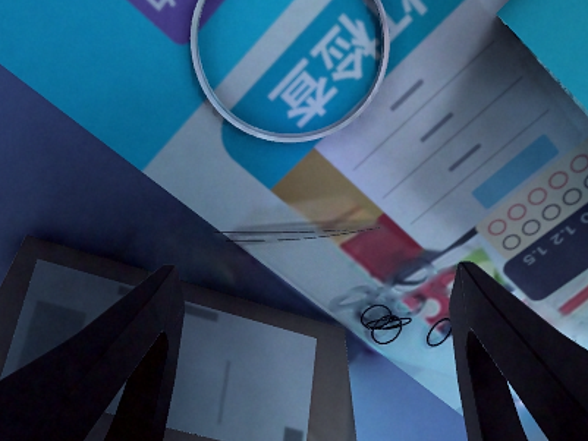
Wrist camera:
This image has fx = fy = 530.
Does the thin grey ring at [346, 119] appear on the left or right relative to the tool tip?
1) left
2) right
2

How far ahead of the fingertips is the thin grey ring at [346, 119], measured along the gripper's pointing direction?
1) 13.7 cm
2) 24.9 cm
1

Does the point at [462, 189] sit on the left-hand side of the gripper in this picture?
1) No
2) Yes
1

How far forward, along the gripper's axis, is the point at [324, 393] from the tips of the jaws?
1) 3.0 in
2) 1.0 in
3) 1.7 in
1

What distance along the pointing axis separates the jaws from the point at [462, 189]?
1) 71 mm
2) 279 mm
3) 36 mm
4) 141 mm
4

